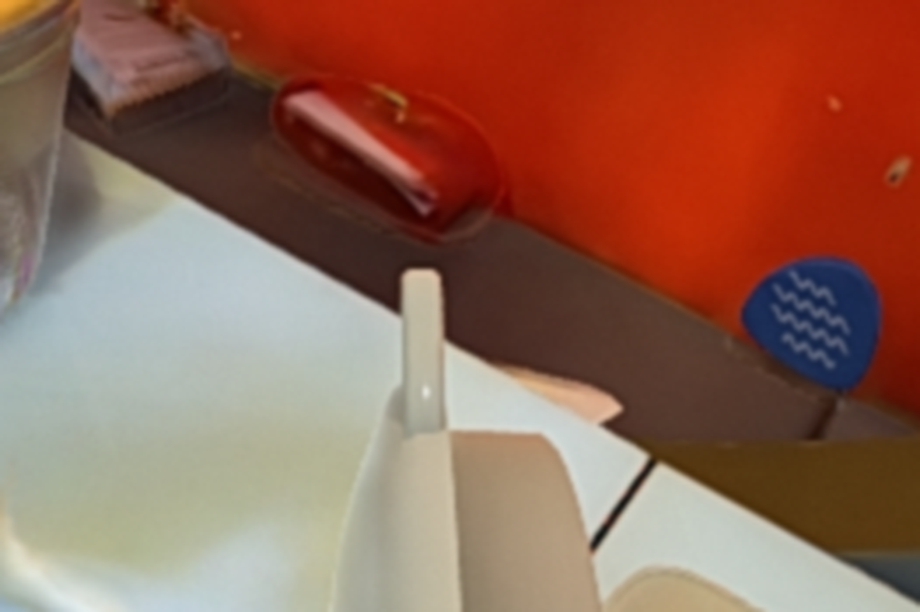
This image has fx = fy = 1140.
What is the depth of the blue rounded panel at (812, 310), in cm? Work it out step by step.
Real size ≈ 17.3 cm
Edges: (782, 265), (860, 381)
Size in the image = √((860 − 782)² + (381 − 265)²) = 140 px
Distance = focal length × real size / size in the image = 1140 × 17.3 / 140 = 140.9 cm
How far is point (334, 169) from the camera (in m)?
1.450
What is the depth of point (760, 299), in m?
1.398
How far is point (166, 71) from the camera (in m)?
1.515
